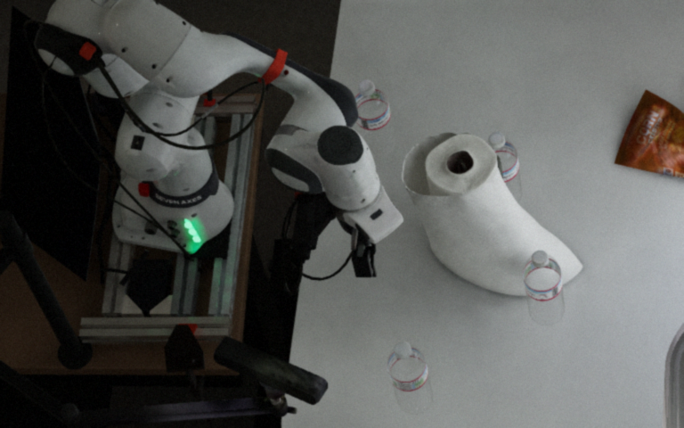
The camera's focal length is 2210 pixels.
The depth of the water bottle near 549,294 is 373 centimetres.
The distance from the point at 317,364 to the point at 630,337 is 54 centimetres.
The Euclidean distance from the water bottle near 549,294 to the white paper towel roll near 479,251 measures 14 centimetres.
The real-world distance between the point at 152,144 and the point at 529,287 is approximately 68 centimetres.
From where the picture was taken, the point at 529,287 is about 372 centimetres away.
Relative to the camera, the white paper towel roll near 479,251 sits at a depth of 376 centimetres.
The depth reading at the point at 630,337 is 380 centimetres.
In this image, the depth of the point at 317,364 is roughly 386 centimetres.
